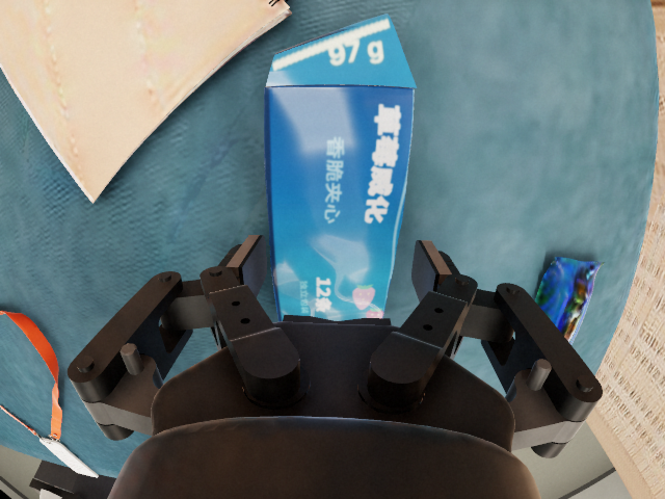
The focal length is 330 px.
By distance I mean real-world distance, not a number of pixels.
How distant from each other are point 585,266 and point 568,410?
186 mm

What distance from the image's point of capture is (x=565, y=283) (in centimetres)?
18.7

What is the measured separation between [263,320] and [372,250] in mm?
66

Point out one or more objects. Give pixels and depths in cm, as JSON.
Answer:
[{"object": "orange lanyard", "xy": [49, 356], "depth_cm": 20.2}, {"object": "blue box", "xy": [343, 250], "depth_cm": 13.4}, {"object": "white badge", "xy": [64, 455], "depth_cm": 29.8}]

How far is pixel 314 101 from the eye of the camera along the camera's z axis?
0.10m

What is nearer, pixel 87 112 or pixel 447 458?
pixel 447 458

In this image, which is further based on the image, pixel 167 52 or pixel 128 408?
pixel 167 52

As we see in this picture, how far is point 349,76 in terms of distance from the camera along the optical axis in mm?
100

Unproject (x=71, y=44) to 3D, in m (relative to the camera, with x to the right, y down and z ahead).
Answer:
(-0.142, -0.111, 0.113)

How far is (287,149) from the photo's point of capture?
4.39 inches

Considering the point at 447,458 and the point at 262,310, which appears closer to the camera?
the point at 447,458

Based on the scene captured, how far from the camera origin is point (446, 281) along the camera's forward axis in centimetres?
11.0

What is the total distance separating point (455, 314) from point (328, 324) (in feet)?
0.11

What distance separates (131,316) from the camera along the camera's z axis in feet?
0.28

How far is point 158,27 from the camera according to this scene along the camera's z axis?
0.389ft

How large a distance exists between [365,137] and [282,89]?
3.3 cm

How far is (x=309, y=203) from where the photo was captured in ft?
0.40

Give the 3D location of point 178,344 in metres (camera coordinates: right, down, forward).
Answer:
(-0.055, 0.034, 0.104)
